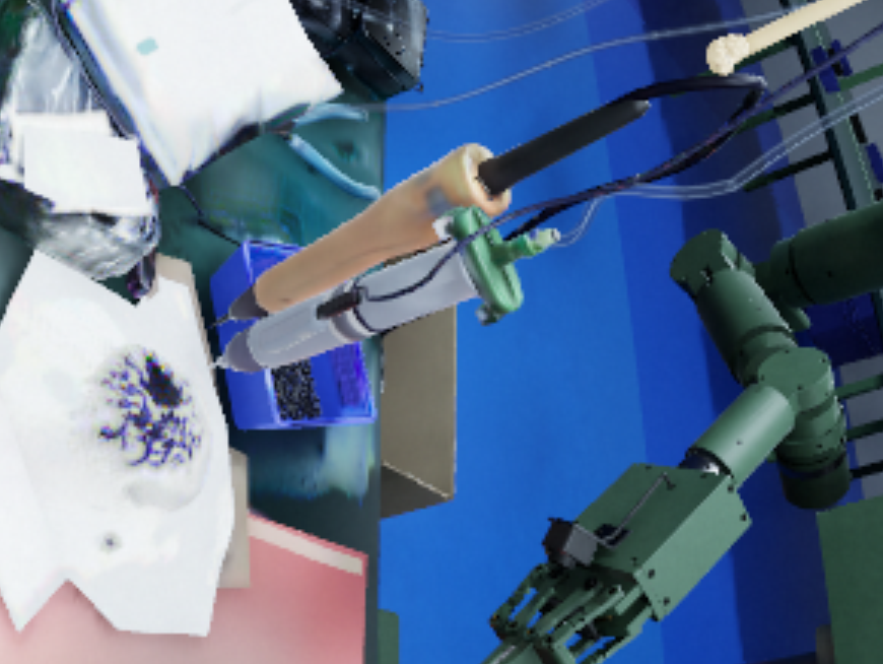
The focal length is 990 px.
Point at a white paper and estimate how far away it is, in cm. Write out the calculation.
Location: (102, 385)
Endpoints: (33, 250), (139, 630)
Apparent size = √((139 − 33)² + (630 − 250)²) = 395 px
Actual size ≈ 20.7 cm
Distance from the camera = focal length × actual size ÷ apparent size = 990 × 20.7 ÷ 395 = 51.9 cm
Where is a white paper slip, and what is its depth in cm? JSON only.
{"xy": [65, 175], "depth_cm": 48.2}
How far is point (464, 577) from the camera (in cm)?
203.8
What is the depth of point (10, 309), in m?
0.484
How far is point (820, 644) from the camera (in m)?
0.573
